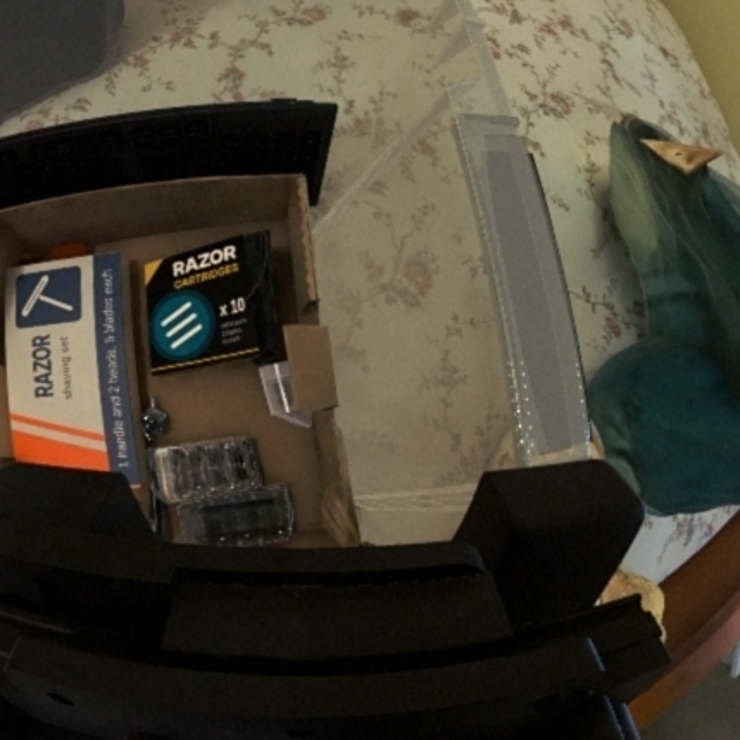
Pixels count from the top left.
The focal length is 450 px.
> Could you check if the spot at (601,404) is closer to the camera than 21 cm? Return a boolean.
False
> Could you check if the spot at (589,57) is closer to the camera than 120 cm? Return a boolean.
True
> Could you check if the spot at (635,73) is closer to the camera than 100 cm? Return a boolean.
True
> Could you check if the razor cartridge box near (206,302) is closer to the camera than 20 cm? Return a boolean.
False
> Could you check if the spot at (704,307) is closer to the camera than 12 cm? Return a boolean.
False
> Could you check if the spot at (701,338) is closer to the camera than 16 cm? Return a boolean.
False
